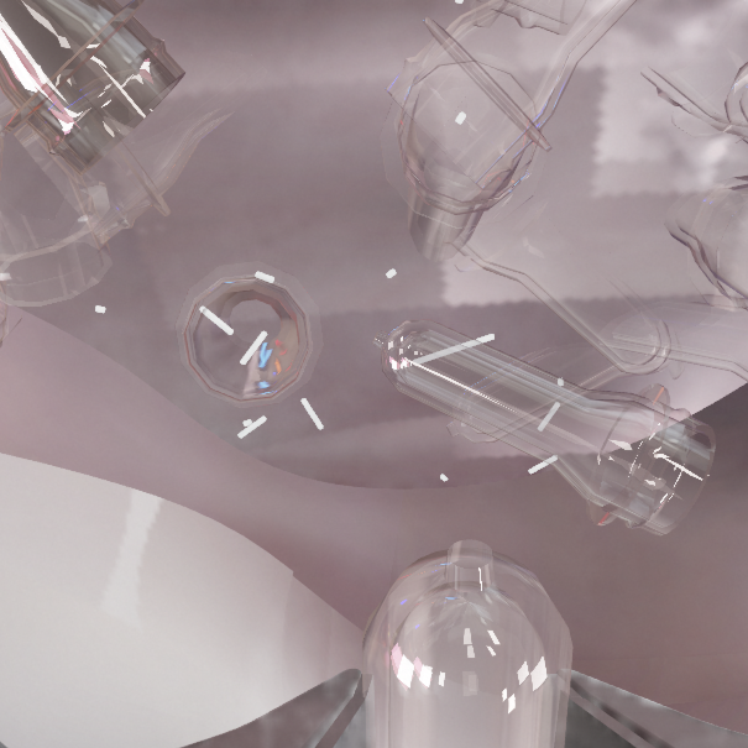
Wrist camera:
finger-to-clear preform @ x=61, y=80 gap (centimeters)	12.8
